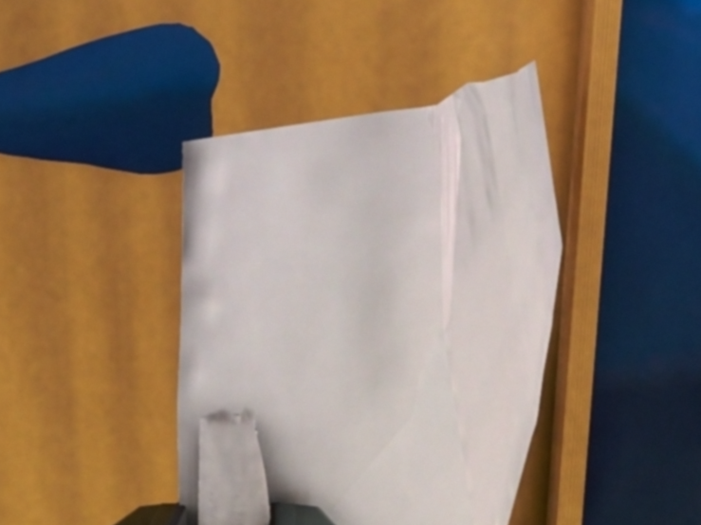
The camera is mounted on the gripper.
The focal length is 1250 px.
In the real scene, the surface at (x=175, y=125) and the surface at (x=378, y=240) are separated by 21.4cm, point to point.
Depth comparison of the surface at (x=378, y=240) and the surface at (x=175, y=125): the farther is the surface at (x=175, y=125).
From the look of it, the surface at (x=488, y=417) is 21.4cm from the camera.
Looking through the camera, the surface at (x=170, y=250) is about 40.2cm away.
Checking the surface at (x=266, y=209) against the surface at (x=141, y=469), the one with less depth is the surface at (x=266, y=209).
